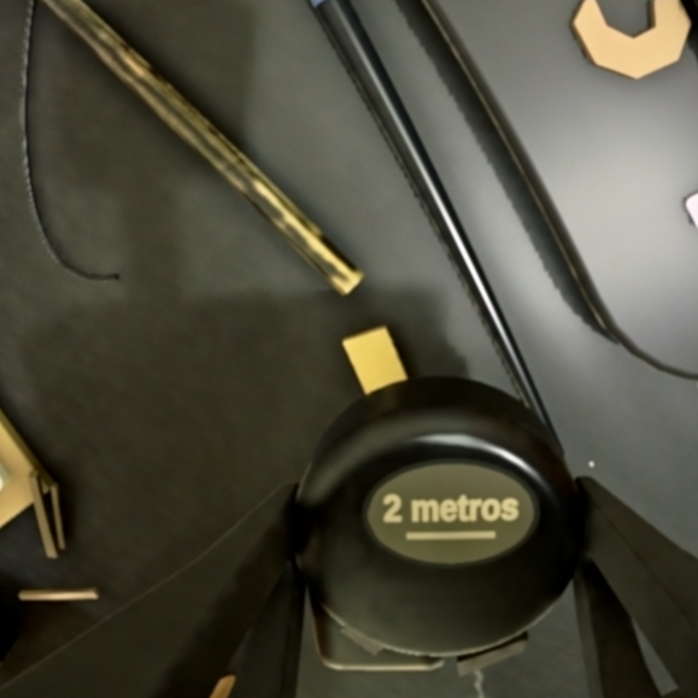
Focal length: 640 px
Would the small tan curved offcut at x=620, y=58 remain out ahead of the end effector after it moves 6 cm forward? Answer yes or no.
no
Side of the small tan curved offcut at x=620, y=58 with respect to the end effector: left or right? Tell me briefly.
To grasp the small tan curved offcut at x=620, y=58, the jaws have to slide right.
How far does the hand have to reach forward to get level with the paintbrush (cm)? Tell me briefly.
To be level with the paintbrush, the gripper must still advance 5.8 cm.
